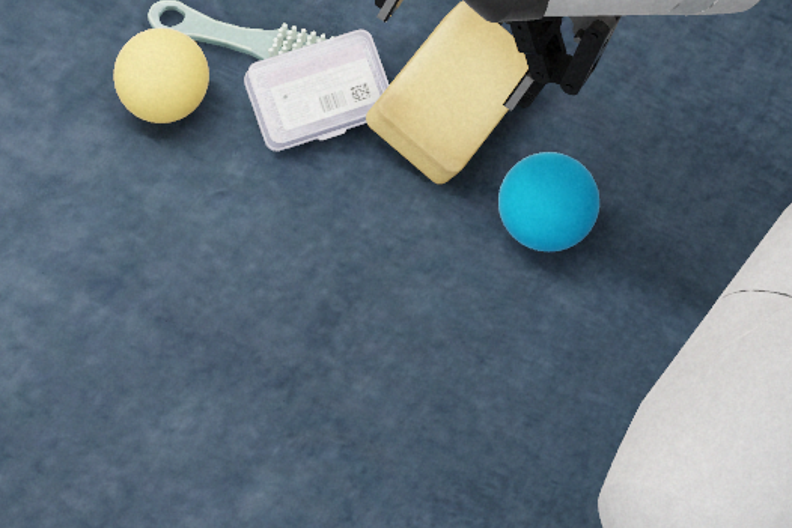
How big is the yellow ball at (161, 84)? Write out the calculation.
Physical size ~ 6.3 cm
Opposite edges: (161, 28), (161, 122)
Size in the image = 122 - 28 = 94 px
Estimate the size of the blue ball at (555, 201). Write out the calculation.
Physical size ~ 6.3 cm
Opposite edges: (498, 201), (599, 201)
Size in the image = 599 - 498 = 101 px
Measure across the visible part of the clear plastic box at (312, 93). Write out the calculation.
Physical size ~ 9.1 cm
Opposite edges: (254, 113), (383, 69)
Size in the image = sqrt((383 - 254)**2 + (113 - 69)**2) = 136 px
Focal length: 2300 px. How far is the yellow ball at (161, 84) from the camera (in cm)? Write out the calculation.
Distance = focal length * physical size / size in the image = 2300 * 6.3 / 94 = 154.1 cm
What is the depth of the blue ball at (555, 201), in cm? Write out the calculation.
Distance = focal length * physical size / size in the image = 2300 * 6.3 / 101 = 143.5 cm
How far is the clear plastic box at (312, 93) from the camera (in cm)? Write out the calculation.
Distance = focal length * physical size / size in the image = 2300 * 9.1 / 136 = 153.9 cm
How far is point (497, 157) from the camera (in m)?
1.534
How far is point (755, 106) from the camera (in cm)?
153.8
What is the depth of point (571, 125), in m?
1.543
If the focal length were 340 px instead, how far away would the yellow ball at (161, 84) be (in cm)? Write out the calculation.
Distance = focal length * physical size / size in the image = 340 * 6.3 / 94 = 22.8 cm
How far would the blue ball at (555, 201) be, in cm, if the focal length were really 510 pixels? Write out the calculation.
Distance = focal length * physical size / size in the image = 510 * 6.3 / 101 = 31.8 cm
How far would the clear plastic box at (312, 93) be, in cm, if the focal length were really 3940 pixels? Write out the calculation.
Distance = focal length * physical size / size in the image = 3940 * 9.1 / 136 = 263.6 cm
